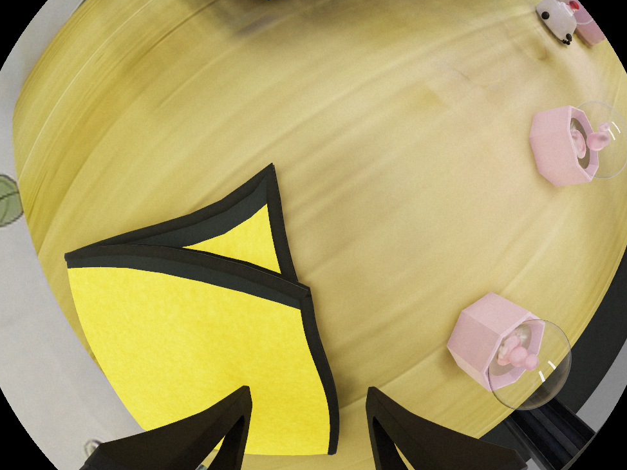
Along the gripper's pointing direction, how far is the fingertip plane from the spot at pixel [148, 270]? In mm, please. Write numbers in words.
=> five millimetres
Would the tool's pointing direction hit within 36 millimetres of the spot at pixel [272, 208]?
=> no
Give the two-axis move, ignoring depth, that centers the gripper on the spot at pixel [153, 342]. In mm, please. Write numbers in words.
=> left eighty-one millimetres, then up nineteen millimetres
